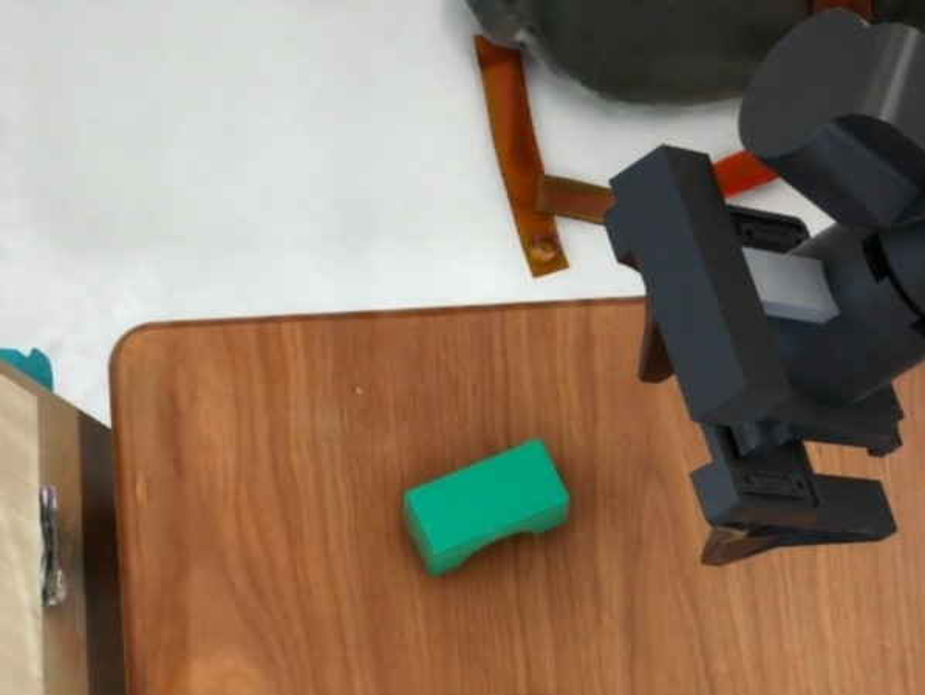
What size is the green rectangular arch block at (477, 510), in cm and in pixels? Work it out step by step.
Real size ≈ 6.4 cm
Edges: (412, 537), (559, 477)
Size in the image = √((559 - 412)² + (537 - 477)²) = 159 px
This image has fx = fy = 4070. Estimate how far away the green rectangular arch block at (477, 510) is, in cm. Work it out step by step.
Distance from the camera = focal length · real size / size in the image = 4070 · 6.4 / 159 = 163.8 cm
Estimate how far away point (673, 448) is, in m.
1.672
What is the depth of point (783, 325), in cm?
139.5
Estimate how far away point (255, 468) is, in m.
1.653
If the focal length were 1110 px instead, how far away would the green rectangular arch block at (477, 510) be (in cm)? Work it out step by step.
Distance from the camera = focal length · real size / size in the image = 1110 · 6.4 / 159 = 44.7 cm
